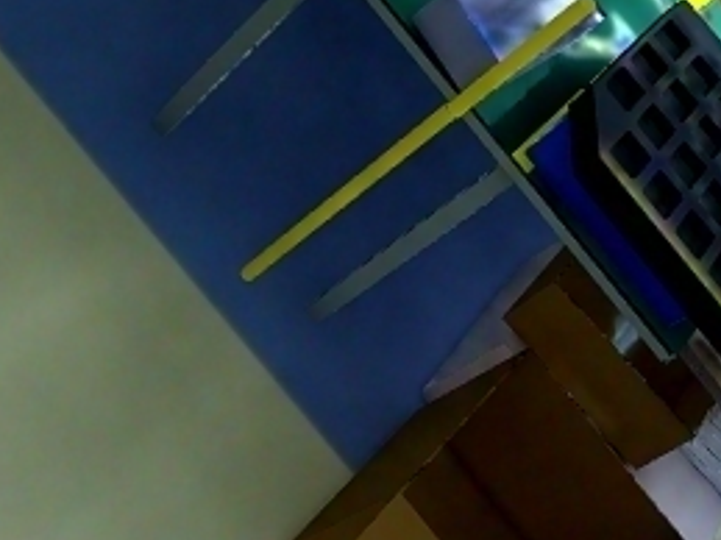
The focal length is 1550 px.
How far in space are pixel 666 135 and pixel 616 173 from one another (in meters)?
0.181

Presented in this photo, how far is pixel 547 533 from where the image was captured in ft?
9.196

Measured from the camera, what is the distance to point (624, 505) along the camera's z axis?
2649 mm

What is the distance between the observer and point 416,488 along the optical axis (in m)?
2.759

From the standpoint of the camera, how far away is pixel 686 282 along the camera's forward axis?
218.6cm

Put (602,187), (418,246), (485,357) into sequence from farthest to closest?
(485,357) → (418,246) → (602,187)

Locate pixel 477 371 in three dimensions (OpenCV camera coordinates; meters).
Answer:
(0.206, 0.179, 2.745)

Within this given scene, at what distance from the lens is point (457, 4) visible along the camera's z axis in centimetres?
224.2

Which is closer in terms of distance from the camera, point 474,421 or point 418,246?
point 418,246

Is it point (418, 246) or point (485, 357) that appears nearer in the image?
point (418, 246)

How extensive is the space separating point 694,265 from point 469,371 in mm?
670

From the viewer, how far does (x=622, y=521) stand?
105.34 inches

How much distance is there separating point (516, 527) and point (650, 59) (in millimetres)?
942

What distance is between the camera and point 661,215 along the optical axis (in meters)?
2.220

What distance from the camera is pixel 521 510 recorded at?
9.219 feet

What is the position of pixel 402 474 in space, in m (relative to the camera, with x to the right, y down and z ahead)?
(0.065, 0.312, 2.406)

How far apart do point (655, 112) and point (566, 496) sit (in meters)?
0.768

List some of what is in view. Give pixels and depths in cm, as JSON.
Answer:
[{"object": "large black tray", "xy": [650, 109], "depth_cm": 229.5}]
